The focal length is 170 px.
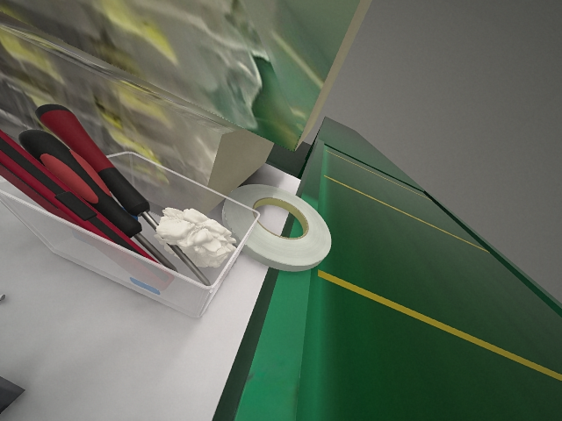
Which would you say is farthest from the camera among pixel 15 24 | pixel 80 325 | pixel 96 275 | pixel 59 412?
pixel 15 24

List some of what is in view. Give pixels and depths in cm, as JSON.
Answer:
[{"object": "screwdriver", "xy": [48, 151], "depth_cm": 9.7}]

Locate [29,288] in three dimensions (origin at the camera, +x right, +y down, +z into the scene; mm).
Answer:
(-149, 46, 103)

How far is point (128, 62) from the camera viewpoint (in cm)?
12.6

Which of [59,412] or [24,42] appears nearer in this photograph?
[59,412]

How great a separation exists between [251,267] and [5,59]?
0.264 metres

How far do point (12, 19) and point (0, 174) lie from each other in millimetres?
196

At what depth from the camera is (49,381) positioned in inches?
3.22

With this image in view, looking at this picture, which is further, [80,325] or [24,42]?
[24,42]

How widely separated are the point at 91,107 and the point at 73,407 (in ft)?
0.648

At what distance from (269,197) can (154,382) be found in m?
0.203

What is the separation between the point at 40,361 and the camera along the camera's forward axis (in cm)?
8.5

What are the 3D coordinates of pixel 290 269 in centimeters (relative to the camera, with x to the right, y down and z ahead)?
(1.0, 6.2, 18.1)

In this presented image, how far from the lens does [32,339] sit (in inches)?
3.51

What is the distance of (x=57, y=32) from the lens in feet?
0.417

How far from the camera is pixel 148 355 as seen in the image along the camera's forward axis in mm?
100

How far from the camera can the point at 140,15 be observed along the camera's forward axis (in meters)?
0.110

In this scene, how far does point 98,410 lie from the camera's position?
81 millimetres
